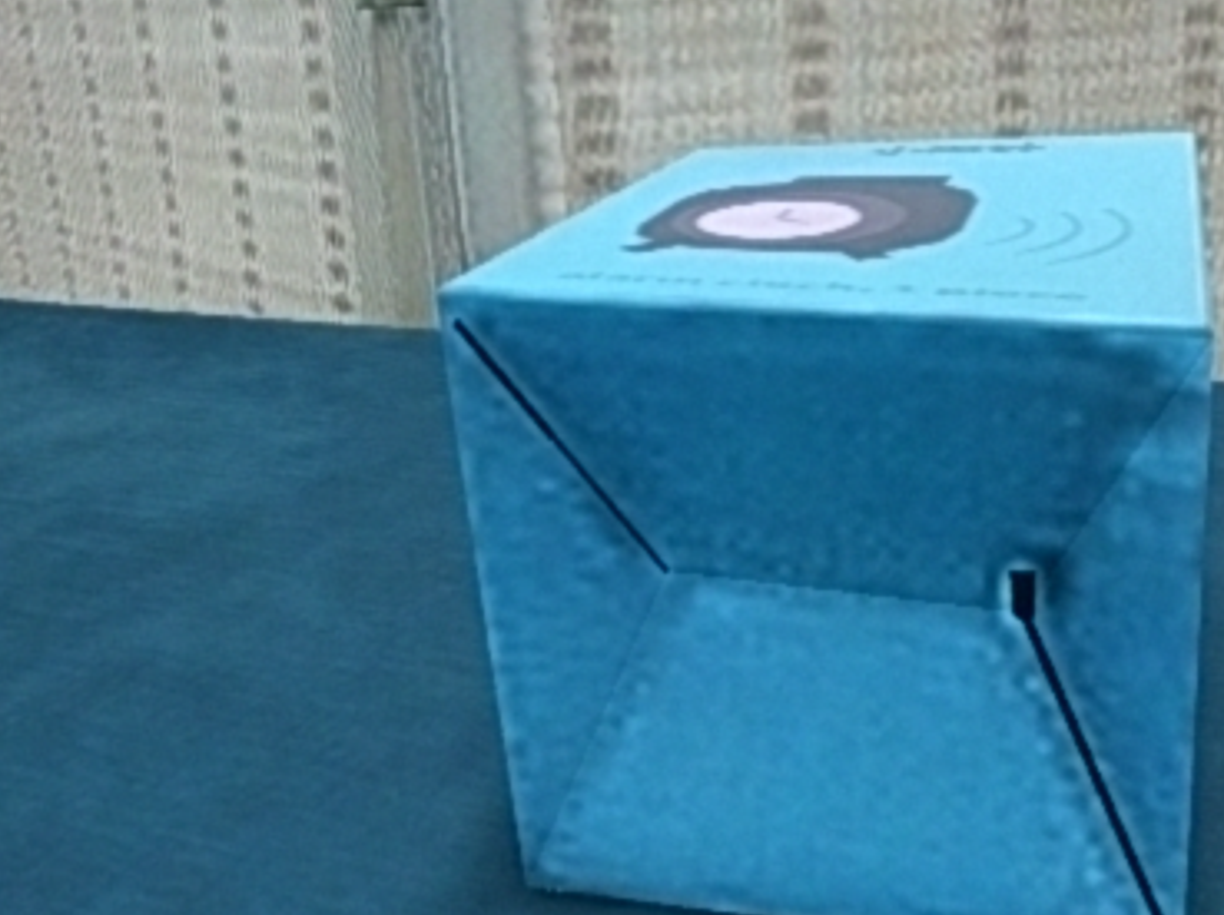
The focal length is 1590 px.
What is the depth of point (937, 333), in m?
0.145
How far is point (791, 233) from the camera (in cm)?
17.4
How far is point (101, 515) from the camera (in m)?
0.310
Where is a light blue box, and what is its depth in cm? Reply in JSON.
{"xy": [827, 668], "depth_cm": 16.4}
